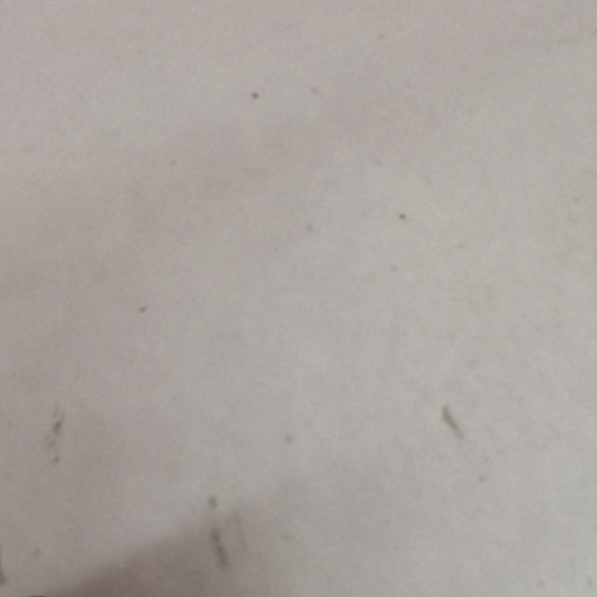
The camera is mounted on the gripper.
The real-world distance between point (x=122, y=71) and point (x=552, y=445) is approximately 7.4 inches.
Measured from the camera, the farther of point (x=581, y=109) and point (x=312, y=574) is point (x=581, y=109).
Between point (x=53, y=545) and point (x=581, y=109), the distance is 8.3 inches.
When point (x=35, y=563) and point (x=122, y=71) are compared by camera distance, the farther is point (x=122, y=71).
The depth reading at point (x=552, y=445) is 7.4 inches.
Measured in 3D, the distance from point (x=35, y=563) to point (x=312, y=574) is 2.7 inches.
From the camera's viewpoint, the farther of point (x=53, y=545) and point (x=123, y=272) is point (x=123, y=272).
